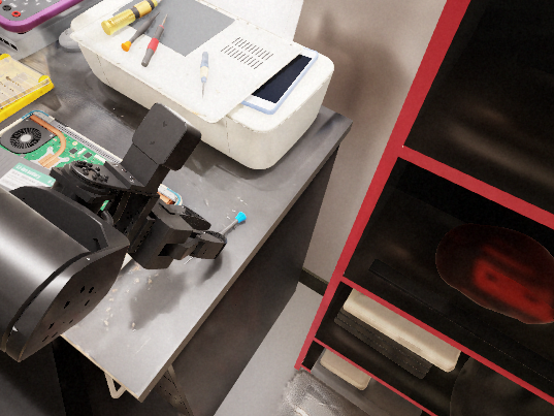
> Is the surface at <305, 219> more than 40 cm from where the picture was taken? Return JSON.
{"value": true}
> does the camera sit more than 31 cm from the red bag at <482, 270>
Return JSON.
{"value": true}
> Please estimate how far the surface at <356, 394> lies from the red bag at <482, 270>. Report lengths in centimeters. Return JSON.
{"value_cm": 59.5}
> please estimate depth for the white vented panel at <227, 82>
Report lengths in centimeters. Return JSON.
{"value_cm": 63.0}
